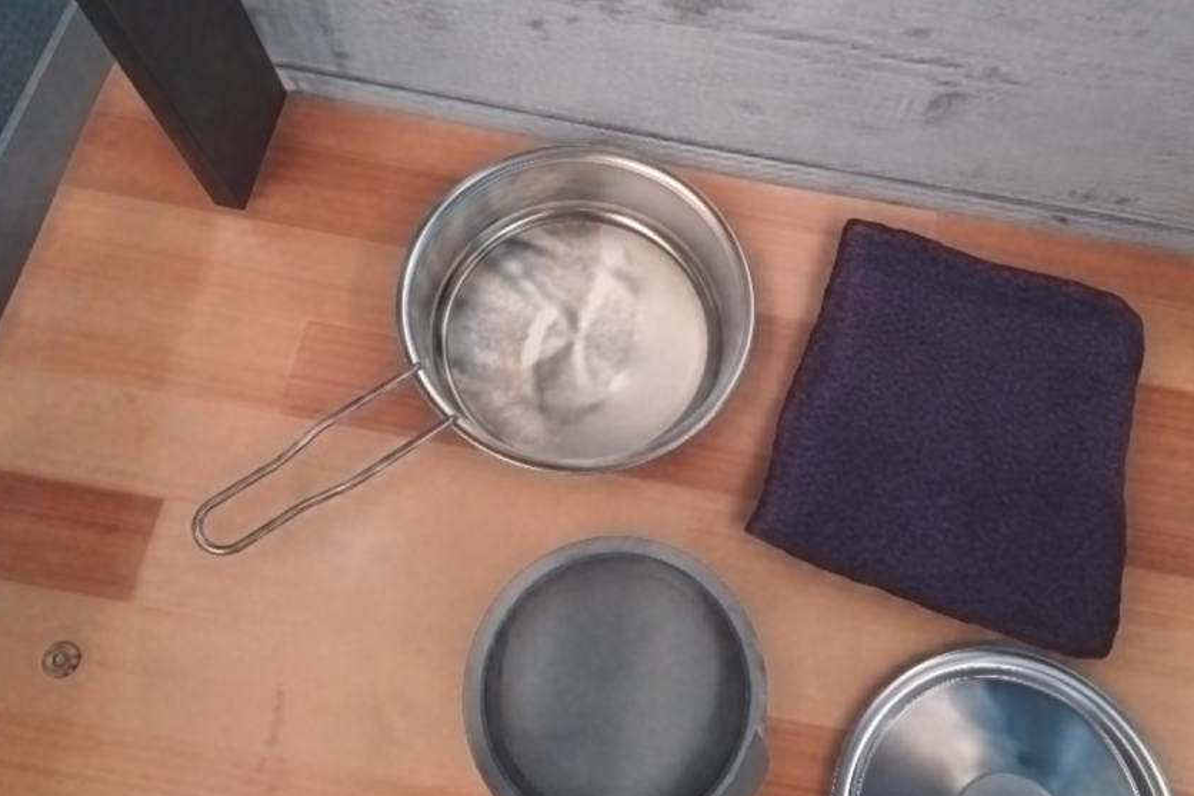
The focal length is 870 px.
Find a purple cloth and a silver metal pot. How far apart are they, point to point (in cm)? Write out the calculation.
Purple cloth: pixel (920, 496), depth ≈ 24.8 cm
Silver metal pot: pixel (547, 370), depth ≈ 26.2 cm
Offset across the image ≈ 11.4 cm
Depth offset = 26.2 − 24.8 = 1.4 cm
Distance = √(offset across the image² + depth offset²) = √(11.4² + 1.4²) = 11.5 cm
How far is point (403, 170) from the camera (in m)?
0.281
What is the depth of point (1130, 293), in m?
0.285
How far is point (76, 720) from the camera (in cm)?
22.4
